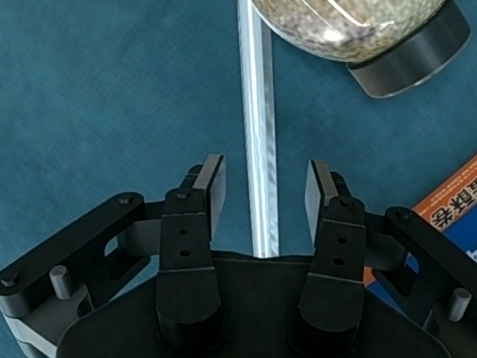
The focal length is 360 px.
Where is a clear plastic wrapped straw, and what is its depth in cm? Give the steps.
Pixel: (264, 159)
Edge pixels: (243, 99), (273, 96)
Size in pixels = √((273 − 243)² + (99 − 96)²) = 30 px
Real size ≈ 1.8 cm
Depth = focal length × real size / size in pixels = 360 × 1.8 / 30 = 21.6 cm
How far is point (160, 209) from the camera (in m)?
0.117
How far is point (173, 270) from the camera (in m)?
0.071
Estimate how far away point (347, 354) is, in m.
0.060
